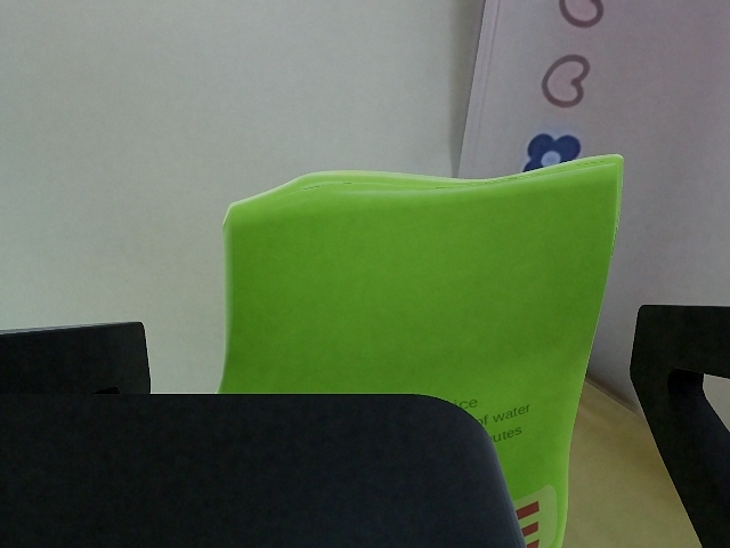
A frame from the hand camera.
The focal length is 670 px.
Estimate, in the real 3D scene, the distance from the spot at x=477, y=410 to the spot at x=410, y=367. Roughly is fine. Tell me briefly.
approx 0.02 m
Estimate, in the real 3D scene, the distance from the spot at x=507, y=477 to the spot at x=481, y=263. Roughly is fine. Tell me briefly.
approx 0.06 m
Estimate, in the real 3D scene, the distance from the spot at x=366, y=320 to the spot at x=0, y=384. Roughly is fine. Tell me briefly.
approx 0.05 m
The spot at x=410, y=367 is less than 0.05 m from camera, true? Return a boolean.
False
